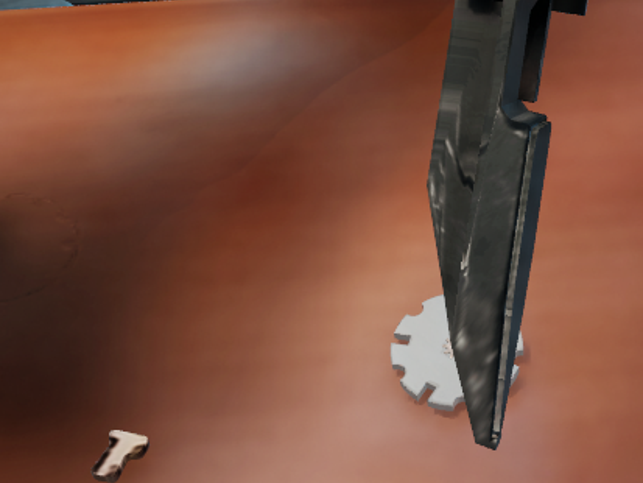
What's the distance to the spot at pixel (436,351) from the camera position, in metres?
0.40 metres or so.
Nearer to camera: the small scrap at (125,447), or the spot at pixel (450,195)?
That would be the spot at pixel (450,195).
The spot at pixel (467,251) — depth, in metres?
I'd estimate 0.28 metres.
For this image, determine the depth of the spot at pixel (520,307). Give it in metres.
0.30 metres from the camera.
